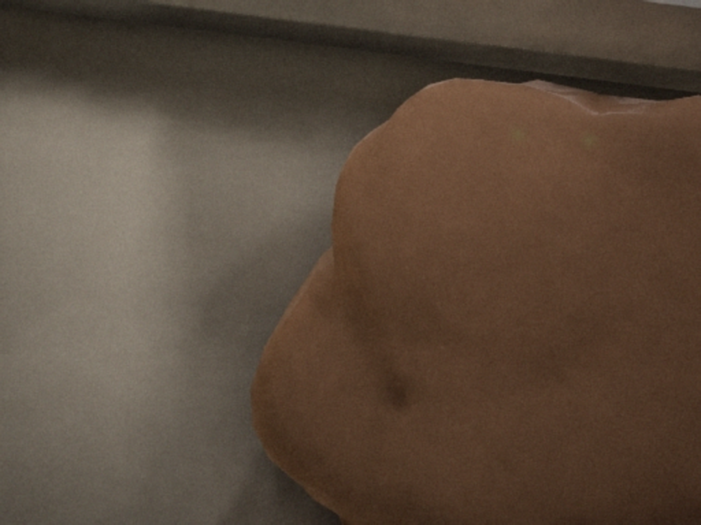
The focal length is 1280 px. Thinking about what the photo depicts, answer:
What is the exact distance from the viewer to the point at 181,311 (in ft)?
0.91

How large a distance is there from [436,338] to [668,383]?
1.65 inches

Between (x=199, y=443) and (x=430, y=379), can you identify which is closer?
(x=430, y=379)

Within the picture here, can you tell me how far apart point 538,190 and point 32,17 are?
153 mm

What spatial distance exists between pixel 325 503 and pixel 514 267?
5.6 centimetres

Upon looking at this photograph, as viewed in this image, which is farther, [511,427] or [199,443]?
[199,443]

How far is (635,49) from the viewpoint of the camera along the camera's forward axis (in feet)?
0.98

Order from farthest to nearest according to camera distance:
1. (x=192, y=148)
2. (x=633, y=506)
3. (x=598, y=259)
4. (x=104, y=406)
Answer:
(x=192, y=148)
(x=104, y=406)
(x=598, y=259)
(x=633, y=506)

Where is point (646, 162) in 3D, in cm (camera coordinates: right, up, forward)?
(5.9, 2.0, 25.6)

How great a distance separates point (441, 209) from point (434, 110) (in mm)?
30

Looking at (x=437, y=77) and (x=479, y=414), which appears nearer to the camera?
(x=479, y=414)

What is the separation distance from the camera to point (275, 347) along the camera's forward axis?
0.24 meters

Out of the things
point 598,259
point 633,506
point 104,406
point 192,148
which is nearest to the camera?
point 633,506

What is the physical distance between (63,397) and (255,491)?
0.04 metres

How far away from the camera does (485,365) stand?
0.23 meters

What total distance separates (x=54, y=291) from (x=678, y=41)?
0.15 m

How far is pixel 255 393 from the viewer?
0.24 m

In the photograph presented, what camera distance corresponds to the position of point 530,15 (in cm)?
29.7

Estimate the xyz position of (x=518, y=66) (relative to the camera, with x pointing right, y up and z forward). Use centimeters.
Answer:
(4.3, 5.0, 32.7)

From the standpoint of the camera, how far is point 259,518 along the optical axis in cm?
24.6

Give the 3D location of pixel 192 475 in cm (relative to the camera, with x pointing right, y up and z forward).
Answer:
(-3.1, -4.2, 25.1)

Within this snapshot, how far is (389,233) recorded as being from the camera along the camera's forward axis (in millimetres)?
246

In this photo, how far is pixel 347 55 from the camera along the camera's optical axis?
0.33 meters
